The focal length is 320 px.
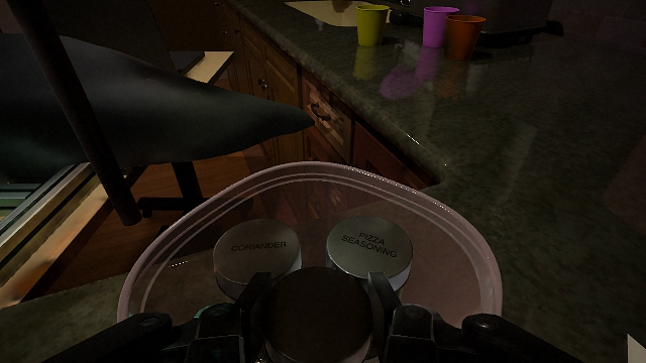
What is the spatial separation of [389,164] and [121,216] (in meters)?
0.450

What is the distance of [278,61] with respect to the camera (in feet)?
3.660

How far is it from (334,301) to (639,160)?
0.465 m

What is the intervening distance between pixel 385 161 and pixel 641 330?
0.371 m

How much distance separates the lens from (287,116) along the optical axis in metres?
0.683

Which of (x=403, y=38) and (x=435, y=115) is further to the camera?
(x=403, y=38)

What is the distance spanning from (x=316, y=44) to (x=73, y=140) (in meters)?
0.586

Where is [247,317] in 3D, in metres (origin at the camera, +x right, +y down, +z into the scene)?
(-0.024, 0.043, 0.102)

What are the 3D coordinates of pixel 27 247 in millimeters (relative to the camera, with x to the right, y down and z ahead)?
(-408, 91, 445)

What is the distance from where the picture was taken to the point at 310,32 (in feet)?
3.176

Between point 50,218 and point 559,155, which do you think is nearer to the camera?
point 559,155

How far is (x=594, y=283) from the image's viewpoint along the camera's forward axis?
0.823 feet

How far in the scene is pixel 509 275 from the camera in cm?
25.8

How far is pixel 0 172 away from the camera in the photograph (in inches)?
21.30

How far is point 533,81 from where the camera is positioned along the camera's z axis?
0.615m

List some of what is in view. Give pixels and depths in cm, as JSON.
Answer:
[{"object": "orange cup", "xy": [455, 45], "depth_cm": 70.5}, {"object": "yellow cup", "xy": [372, 31], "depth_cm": 80.7}]

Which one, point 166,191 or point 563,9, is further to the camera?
point 166,191

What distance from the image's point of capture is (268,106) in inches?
25.75
